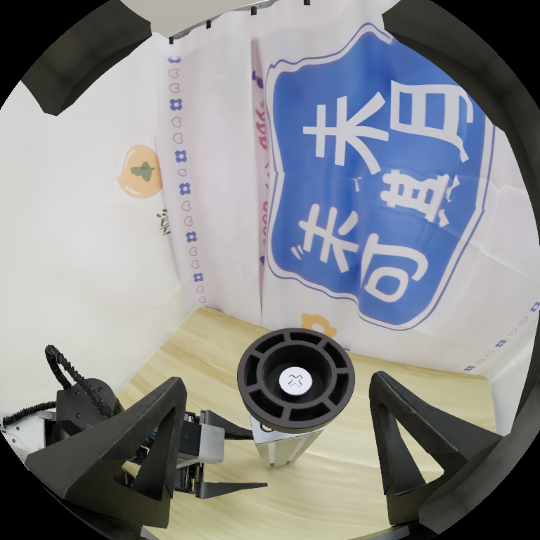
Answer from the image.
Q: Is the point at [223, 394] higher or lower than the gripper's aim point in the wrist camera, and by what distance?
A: Down: 355 mm.
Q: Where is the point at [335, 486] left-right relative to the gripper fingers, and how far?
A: Right: 121 mm.
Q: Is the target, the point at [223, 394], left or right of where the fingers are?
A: Left.
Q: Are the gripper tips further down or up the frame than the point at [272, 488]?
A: Up.
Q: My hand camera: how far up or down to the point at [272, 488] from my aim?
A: Down: 395 mm.
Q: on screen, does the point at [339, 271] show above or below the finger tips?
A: Above.
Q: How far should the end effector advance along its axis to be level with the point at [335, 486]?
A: ~15 mm.
